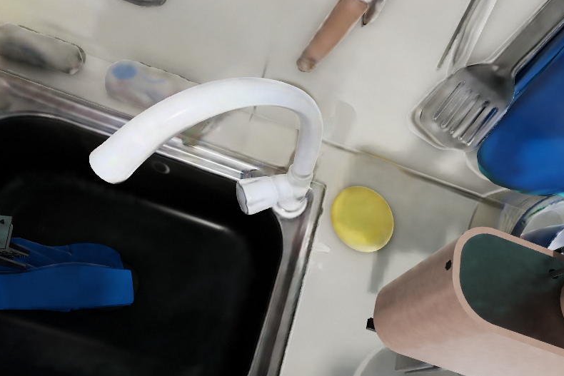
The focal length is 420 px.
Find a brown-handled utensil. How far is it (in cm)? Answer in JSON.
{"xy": [371, 6], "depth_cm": 40.5}
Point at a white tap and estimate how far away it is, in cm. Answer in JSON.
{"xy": [293, 204], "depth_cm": 55.5}
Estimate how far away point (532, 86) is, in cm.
42.1
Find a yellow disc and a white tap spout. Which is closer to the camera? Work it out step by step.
Yellow disc: at (358, 207), depth ~ 57.8 cm
White tap spout: at (183, 113), depth ~ 27.3 cm
Depths: 27.3 < 57.8
Closer: white tap spout
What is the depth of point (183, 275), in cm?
62.7
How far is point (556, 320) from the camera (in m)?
0.195
